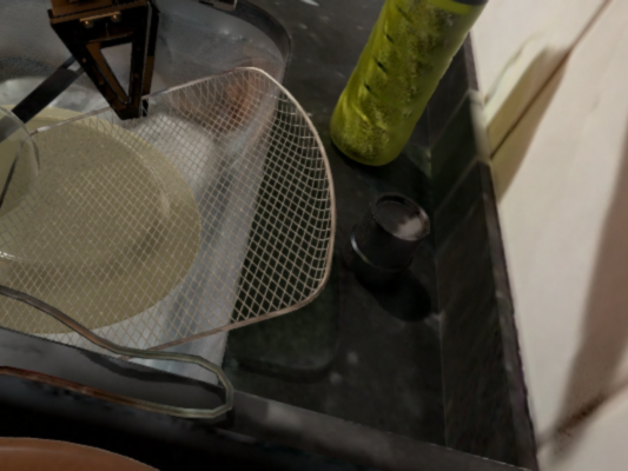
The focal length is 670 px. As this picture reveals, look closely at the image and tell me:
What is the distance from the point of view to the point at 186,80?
0.65m

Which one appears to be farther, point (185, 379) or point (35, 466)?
point (185, 379)

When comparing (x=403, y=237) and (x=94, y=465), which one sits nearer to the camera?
(x=94, y=465)

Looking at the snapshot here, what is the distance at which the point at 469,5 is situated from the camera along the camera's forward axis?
0.40 meters

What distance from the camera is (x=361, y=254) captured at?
406mm

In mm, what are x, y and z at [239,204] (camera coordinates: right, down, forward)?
(-56, -23, 502)

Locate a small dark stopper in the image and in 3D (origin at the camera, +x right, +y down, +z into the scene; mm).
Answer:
[400, 217], at (52, -11, 405)

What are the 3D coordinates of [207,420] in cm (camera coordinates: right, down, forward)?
(-3.2, 5.6, 20.1)

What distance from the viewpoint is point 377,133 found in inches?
18.30

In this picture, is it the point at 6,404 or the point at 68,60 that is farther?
the point at 68,60

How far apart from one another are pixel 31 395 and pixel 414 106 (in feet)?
1.07

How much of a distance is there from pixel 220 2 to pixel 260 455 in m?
0.36

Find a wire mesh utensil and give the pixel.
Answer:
(266, 75)

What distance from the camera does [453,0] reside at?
1.282ft

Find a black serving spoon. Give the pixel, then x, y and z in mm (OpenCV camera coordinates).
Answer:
[35, 104], at (-222, -105, 535)

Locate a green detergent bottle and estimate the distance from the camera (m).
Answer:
(369,110), 0.455 m

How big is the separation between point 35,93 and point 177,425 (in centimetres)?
43.0

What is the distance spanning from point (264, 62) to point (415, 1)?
242mm

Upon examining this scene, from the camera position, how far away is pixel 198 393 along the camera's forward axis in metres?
0.21

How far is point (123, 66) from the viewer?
0.64m

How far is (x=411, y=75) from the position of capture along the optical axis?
431 mm
